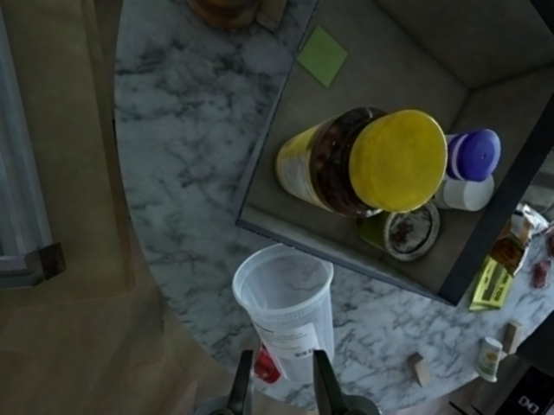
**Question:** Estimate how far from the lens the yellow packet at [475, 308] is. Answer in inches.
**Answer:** 16.0 inches

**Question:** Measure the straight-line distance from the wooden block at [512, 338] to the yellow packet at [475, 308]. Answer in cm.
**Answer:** 15.4 centimetres

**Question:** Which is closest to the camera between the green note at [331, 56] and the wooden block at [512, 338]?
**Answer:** The green note

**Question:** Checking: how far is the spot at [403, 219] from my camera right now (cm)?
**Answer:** 27.0 centimetres

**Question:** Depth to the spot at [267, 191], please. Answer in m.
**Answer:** 0.255 metres

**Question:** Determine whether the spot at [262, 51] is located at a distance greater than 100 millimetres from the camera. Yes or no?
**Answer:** Yes

